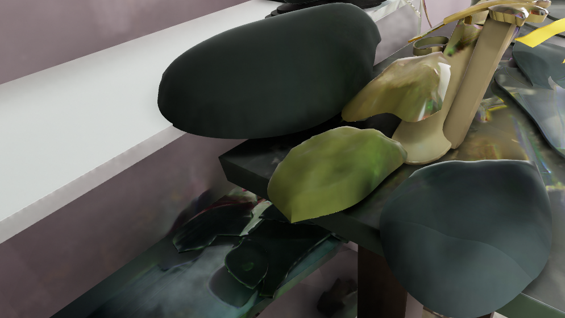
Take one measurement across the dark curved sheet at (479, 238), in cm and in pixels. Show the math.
Actual size ~ 11.1 cm
Edge pixels: (380, 241), (551, 237)
Size in the image = sqrt((551 - 380)**2 + (241 - 237)**2) = 171 px
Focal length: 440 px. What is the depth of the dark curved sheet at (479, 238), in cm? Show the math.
Depth = focal length * actual size / size in the image = 440 * 11.1 / 171 = 28.6 cm
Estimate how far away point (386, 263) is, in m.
0.38
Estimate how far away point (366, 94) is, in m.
0.43
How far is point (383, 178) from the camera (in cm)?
36.1
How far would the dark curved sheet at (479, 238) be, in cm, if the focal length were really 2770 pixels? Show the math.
Depth = focal length * actual size / size in the image = 2770 * 11.1 / 171 = 179.8 cm
